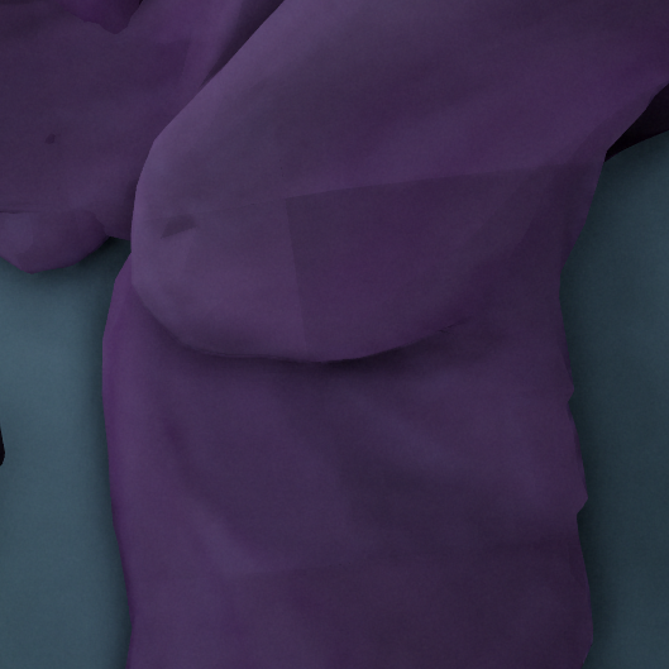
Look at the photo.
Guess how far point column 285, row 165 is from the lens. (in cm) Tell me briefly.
Looks like 11.4 centimetres.
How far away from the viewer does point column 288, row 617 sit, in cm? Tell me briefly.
About 13.0 centimetres from the camera.
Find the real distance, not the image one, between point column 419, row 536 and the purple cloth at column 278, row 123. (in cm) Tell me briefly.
About 5.5 centimetres apart.
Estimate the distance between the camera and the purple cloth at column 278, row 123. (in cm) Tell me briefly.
Estimated at 11.2 centimetres.
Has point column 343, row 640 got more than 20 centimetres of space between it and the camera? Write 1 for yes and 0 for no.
0
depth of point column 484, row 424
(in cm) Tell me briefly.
Approximately 12.1 centimetres.
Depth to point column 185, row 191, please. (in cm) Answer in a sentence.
It's roughly 11.5 centimetres from the lens.
